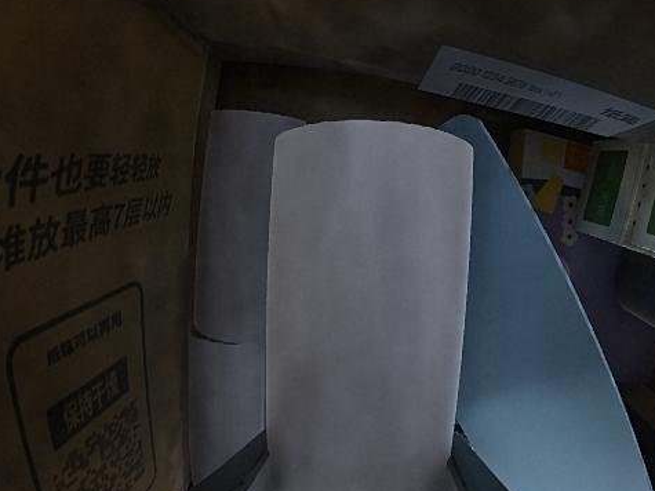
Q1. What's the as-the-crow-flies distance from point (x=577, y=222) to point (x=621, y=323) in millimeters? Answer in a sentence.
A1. The actual distance between point (x=577, y=222) and point (x=621, y=323) is close to 69 millimetres.

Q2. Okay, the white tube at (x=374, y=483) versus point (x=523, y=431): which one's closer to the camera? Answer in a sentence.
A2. The nearer to the camera, of the white tube at (x=374, y=483) and point (x=523, y=431), is the white tube at (x=374, y=483).

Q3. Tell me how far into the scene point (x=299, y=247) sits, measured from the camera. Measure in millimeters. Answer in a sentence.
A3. Seen from the camera, point (x=299, y=247) lies at a depth of 69 millimetres.

